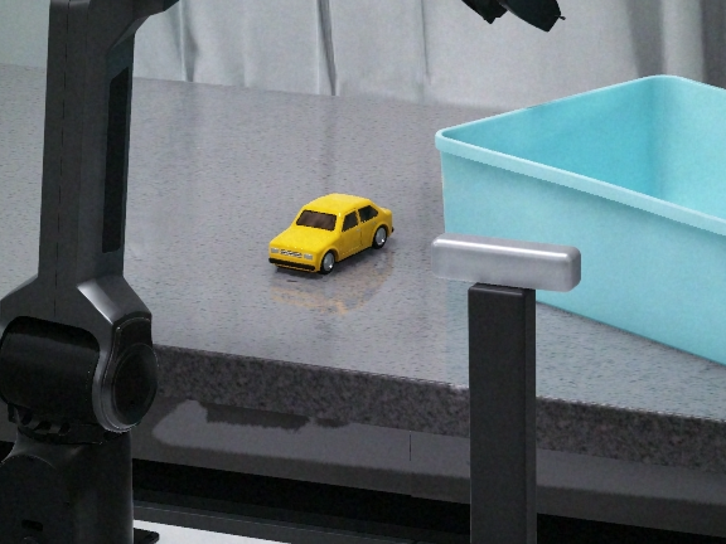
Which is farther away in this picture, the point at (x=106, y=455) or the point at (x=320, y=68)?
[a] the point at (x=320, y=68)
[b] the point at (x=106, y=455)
a
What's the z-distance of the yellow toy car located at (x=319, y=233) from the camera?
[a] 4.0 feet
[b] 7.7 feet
b
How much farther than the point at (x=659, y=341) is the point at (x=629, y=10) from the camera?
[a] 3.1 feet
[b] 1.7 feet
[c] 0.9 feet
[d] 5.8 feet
b
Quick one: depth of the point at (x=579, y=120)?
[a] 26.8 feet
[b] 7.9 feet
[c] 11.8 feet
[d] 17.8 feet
b
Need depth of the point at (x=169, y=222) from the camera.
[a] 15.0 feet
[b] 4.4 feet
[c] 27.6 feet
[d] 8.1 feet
d
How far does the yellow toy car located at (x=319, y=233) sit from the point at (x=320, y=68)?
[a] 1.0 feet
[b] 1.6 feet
b
